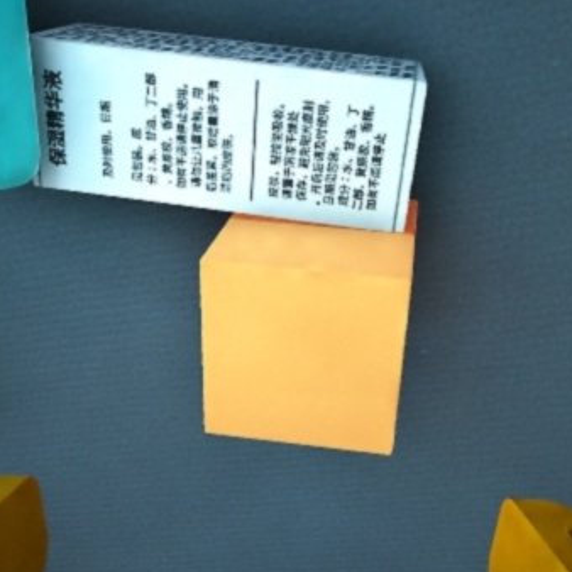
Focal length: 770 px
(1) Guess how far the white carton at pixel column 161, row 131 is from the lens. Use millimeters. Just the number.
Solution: 132
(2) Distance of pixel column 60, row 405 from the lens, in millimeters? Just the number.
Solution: 192
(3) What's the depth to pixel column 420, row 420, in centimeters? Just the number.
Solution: 17.4
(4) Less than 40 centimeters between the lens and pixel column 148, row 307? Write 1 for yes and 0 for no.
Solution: 1
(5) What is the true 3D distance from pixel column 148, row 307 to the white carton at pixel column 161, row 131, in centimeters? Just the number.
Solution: 5.4
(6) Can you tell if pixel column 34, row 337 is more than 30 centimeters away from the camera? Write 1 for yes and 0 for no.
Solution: 0
